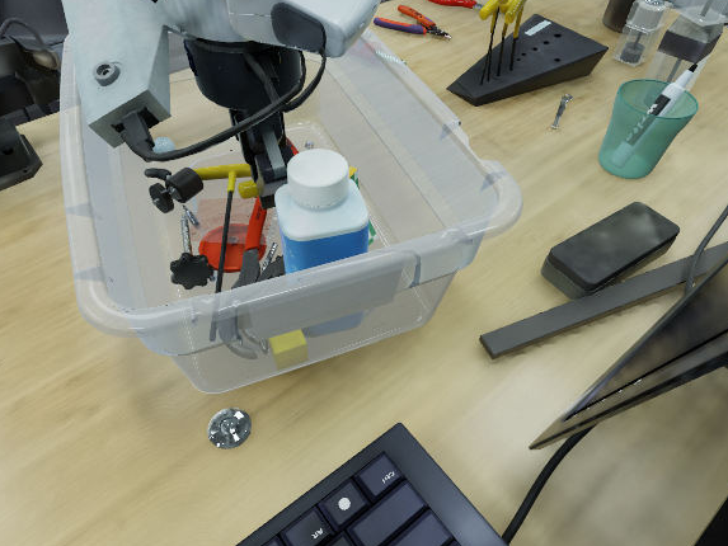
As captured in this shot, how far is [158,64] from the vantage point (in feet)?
0.891

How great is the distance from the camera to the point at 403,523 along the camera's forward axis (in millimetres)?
255

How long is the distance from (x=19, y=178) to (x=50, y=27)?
1.726 feet

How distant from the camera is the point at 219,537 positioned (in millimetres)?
312

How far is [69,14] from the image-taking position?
0.303m

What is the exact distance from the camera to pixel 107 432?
1.164 ft

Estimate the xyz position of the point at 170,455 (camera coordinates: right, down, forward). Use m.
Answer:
(-0.136, 0.128, 0.346)

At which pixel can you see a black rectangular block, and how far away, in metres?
(610,244), 0.449 metres

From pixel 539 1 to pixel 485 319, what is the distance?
0.715m

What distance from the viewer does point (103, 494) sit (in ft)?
1.073

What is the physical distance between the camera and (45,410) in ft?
1.195

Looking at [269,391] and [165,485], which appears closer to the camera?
[165,485]

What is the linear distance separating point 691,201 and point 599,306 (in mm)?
217

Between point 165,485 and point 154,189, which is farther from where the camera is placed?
point 154,189

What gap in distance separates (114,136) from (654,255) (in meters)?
0.452

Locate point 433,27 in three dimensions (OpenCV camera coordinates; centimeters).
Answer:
(10.9, -38.6, 79.0)

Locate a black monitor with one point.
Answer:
(682,332)

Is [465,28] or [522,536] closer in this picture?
[522,536]

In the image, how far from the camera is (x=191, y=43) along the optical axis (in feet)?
1.007

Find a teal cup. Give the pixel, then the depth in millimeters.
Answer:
(630, 158), 538 millimeters
